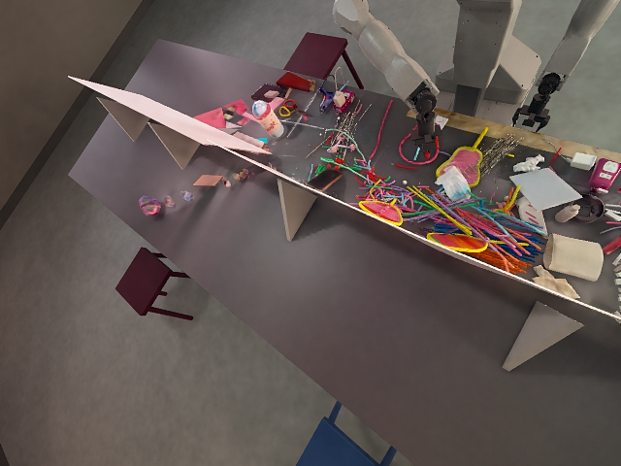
Along the camera's viewing axis, the crumpled white tissue near (456, 183) is 3 feet out.
Measured from the camera, the pale rectangular board near (540, 189) is 3 feet away.
Looking through the camera, the cream hollow cylinder near (572, 250) is about 3 feet away.
The pale rectangular board near (540, 189) and pixel (277, 452) sit about 6 feet from each other.
